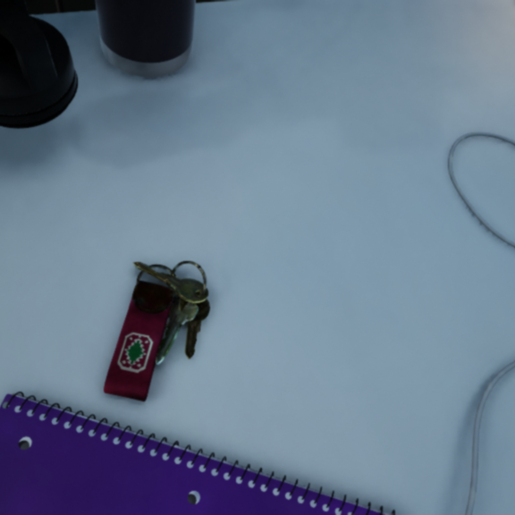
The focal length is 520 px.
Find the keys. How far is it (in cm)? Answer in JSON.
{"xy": [147, 299], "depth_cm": 36.4}
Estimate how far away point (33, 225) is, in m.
0.389
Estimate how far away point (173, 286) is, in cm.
36.8
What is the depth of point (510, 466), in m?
0.357
